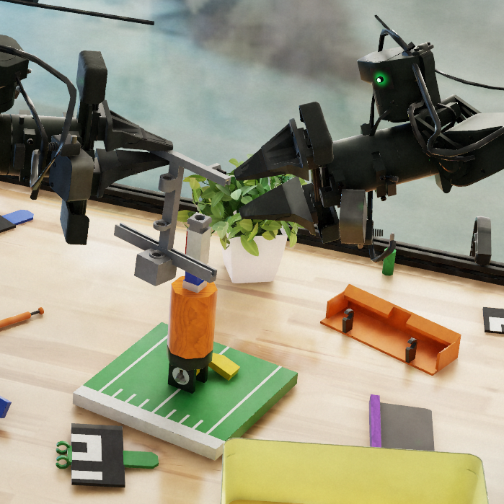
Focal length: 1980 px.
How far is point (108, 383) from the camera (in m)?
2.042
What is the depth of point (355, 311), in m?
2.240
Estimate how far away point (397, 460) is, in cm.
190.2
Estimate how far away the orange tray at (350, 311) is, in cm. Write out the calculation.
Actual size ≈ 16.0 cm
Edge pixels: (327, 301), (455, 359)
Size in the image = √((455 - 327)² + (359 - 301)²) = 141 px
Depth = focal length × actual size / size in the image = 1980 × 16.0 / 141 = 224.7 cm
